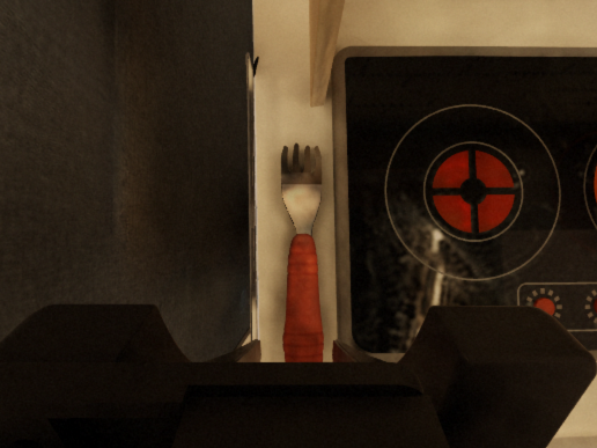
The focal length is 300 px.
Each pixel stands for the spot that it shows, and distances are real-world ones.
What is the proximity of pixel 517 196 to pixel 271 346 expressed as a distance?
173 millimetres

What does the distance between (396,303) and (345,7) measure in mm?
185

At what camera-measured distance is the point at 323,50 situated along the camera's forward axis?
4.77 inches

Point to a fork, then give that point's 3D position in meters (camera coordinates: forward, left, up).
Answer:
(304, 212), at (0.172, -0.004, 0.008)

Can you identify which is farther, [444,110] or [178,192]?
[178,192]

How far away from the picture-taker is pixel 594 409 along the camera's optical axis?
0.590 ft

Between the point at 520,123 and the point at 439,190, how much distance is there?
0.07 m

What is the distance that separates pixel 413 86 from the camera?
0.577ft

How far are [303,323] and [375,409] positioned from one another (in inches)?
5.29

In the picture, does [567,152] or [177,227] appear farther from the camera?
[177,227]

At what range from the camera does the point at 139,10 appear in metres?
0.30

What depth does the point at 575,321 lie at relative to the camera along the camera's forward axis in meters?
0.18

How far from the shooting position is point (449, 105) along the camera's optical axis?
17.6 centimetres

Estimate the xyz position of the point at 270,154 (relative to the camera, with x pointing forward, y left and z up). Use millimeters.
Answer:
(180, 17, 44)

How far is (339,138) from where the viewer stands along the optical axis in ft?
0.58

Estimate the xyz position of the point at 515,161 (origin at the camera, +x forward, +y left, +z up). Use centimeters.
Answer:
(17.6, -13.2, 3.9)

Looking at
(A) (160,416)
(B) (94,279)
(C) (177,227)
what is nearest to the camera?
(A) (160,416)

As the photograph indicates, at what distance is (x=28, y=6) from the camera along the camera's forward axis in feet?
0.60
